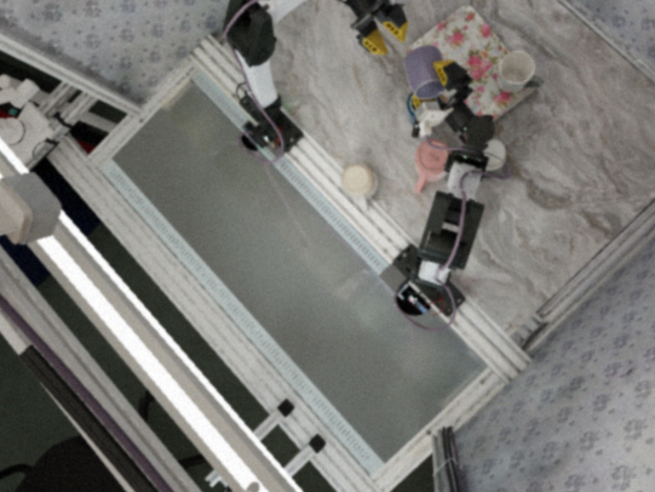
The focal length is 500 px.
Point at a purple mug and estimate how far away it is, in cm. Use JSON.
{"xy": [429, 76], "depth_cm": 106.5}
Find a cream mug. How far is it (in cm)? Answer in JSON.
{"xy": [352, 178], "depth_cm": 123.7}
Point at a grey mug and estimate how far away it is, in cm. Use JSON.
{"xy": [522, 67], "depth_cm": 124.8}
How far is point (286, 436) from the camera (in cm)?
208.9
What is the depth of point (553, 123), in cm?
127.2
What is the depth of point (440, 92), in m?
1.120
